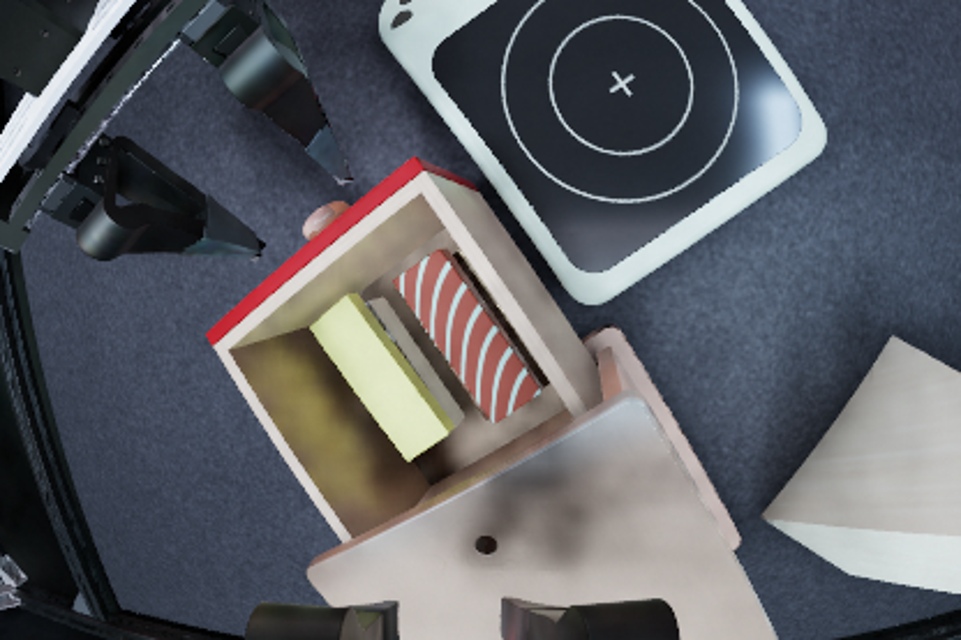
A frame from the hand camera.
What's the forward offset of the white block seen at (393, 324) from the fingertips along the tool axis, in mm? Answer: The fingertips would come level with the white block seen at (393, 324) after a forward move of 93 millimeters.
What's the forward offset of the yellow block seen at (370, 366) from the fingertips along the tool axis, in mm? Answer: The fingertips would come level with the yellow block seen at (370, 366) after a forward move of 78 millimeters.
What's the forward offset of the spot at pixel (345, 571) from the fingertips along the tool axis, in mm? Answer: The fingertips would come level with the spot at pixel (345, 571) after a forward move of 40 millimeters.
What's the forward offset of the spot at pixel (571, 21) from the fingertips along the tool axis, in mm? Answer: The fingertips would come level with the spot at pixel (571, 21) after a forward move of 12 millimeters.
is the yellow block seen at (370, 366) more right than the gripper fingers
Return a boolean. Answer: False
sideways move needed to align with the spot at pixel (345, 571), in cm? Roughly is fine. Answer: The side-to-side move that centers the gripper on the spot at pixel (345, 571) is 4 centimeters left.
